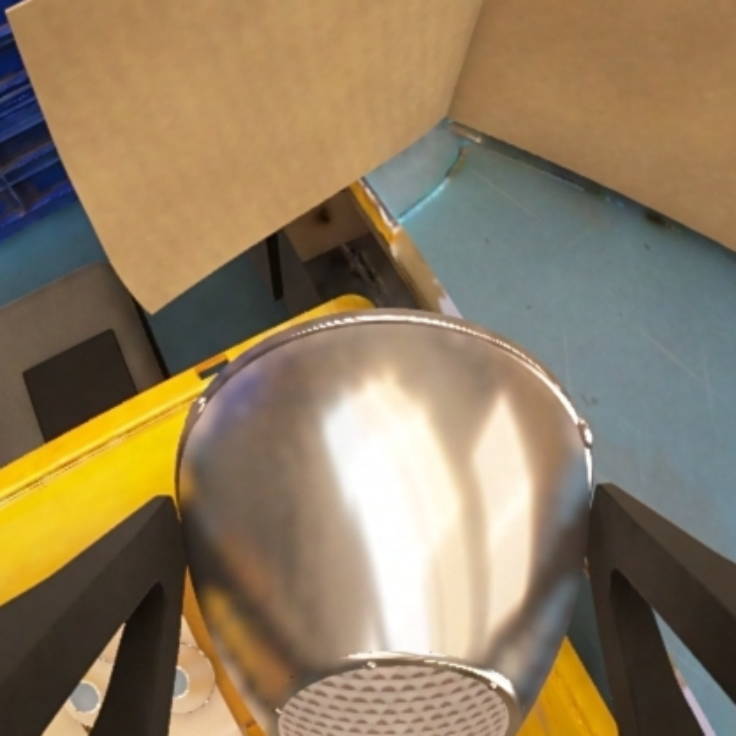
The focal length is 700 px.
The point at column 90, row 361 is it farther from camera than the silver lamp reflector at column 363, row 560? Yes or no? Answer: yes
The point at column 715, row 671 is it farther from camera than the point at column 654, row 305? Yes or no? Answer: no
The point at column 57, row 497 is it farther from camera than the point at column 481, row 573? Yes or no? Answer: yes
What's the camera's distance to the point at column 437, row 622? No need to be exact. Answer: It's roughly 7 centimeters from the lens.
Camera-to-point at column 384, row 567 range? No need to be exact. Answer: Roughly 7 centimeters.
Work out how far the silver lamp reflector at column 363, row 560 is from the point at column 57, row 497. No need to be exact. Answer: That's roughly 41 centimeters.
